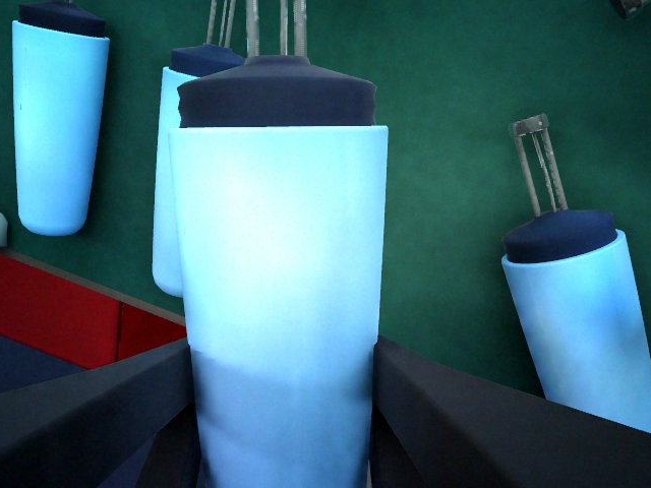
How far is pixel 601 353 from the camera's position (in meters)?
0.17

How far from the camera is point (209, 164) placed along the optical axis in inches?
3.18

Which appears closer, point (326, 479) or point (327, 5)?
point (326, 479)

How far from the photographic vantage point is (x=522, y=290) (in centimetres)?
17.4

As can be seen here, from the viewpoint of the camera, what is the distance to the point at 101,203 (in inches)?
10.34

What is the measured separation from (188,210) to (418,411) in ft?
0.15

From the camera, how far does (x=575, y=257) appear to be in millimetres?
162

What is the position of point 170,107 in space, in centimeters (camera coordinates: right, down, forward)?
(-5.5, -4.8, 20.0)

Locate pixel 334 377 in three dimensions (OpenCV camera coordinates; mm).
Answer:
(1, 21, 89)

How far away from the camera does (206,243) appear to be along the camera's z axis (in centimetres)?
8.4

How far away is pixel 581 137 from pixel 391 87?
0.07 meters

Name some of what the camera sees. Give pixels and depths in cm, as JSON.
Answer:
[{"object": "blue handle", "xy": [598, 343], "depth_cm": 16.5}]

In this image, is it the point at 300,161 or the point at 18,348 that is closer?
the point at 300,161

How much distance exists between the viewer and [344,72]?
211mm

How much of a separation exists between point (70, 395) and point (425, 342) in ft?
0.57

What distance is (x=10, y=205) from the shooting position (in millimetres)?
283

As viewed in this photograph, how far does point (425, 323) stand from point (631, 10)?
120 millimetres

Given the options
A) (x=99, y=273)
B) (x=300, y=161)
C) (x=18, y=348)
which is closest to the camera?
(x=300, y=161)
